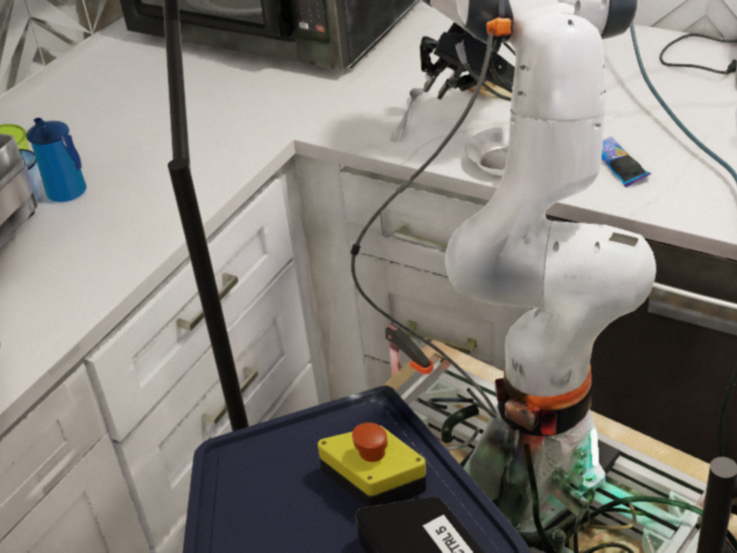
**Compute the depth of the blue container located at x=58, y=171 in camera coordinates. Report lengths in metres.**
1.87

**Compare the drawer located at x=164, y=350 with point x=592, y=506: which one is closer to the camera?**
point x=592, y=506

**How far does point x=693, y=305 lie from the point of view of this shot in metres?**
1.73

**From the camera, how far is the snack packet located at x=611, y=156 in metres?**
1.85

**Report the point-to-point distance between the snack packet located at x=611, y=156 and the blue container located at x=58, y=171. Report lengths in metres.**
0.93

